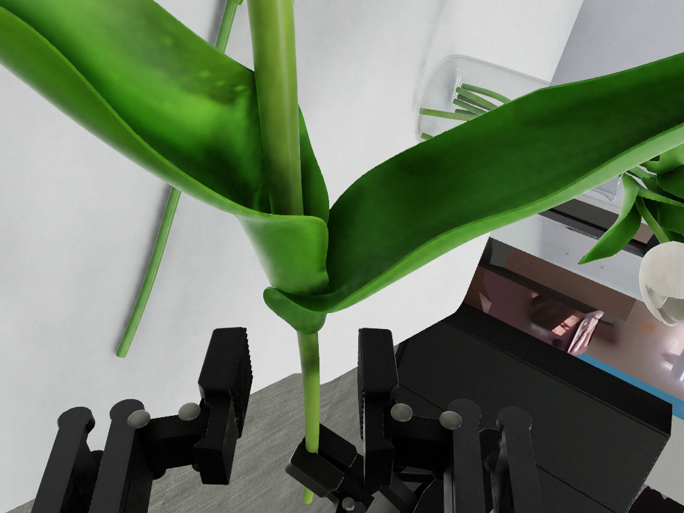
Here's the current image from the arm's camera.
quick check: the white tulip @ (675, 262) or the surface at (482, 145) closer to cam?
surface at (482, 145)
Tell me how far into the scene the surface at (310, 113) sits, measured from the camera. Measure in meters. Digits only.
0.351
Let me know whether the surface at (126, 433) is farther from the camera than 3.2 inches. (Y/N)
Y
